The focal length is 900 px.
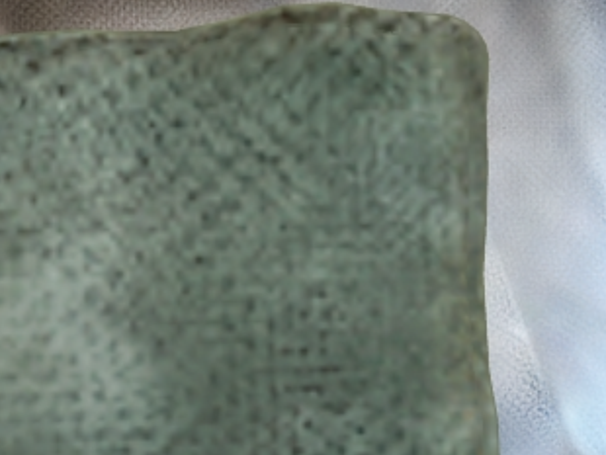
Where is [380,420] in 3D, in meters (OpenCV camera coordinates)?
(0.007, 0.018, 0.085)

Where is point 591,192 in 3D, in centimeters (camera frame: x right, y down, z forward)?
(11.0, -1.3, 36.7)

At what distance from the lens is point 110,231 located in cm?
8.3

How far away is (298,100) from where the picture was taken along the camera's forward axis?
3.45 inches

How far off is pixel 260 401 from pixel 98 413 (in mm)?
15

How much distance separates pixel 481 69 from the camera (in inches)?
3.53

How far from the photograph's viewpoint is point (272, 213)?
0.086 metres

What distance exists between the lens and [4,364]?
0.262 feet

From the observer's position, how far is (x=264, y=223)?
8.6cm

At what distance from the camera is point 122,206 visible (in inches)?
3.30

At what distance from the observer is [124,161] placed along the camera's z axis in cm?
8.4

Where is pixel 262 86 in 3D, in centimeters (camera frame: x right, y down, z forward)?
(-0.4, -1.3, 8.7)

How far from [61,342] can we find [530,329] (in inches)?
11.85

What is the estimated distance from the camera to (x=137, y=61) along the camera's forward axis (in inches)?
3.38

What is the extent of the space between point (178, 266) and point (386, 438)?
1.00 inches

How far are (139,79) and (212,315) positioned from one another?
23 mm
